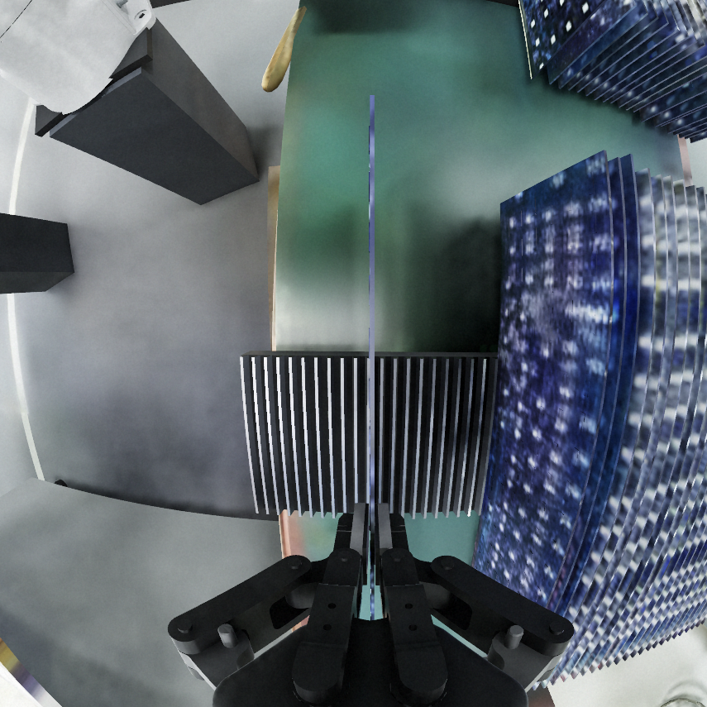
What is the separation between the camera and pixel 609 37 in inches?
5.33

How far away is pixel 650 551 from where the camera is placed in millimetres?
149

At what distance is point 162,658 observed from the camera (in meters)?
0.341

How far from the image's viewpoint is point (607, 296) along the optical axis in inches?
5.11

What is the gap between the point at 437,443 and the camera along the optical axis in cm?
27.0

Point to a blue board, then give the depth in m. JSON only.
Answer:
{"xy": [371, 399], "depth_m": 0.130}

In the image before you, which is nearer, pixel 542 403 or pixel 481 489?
pixel 542 403

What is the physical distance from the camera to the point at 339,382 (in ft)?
0.873

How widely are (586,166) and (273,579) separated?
21.9cm

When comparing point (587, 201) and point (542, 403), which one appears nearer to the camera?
point (587, 201)

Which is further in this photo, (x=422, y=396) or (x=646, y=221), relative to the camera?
(x=422, y=396)

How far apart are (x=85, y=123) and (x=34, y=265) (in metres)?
0.532

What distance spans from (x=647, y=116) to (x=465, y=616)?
0.397m

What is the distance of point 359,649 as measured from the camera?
8.0cm

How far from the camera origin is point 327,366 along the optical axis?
0.264 m

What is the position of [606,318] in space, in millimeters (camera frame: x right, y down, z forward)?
(110, -15, 131)

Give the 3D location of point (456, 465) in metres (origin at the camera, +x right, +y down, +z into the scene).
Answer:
(0.081, 0.090, 0.273)

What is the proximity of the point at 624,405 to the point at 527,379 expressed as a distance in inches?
2.99
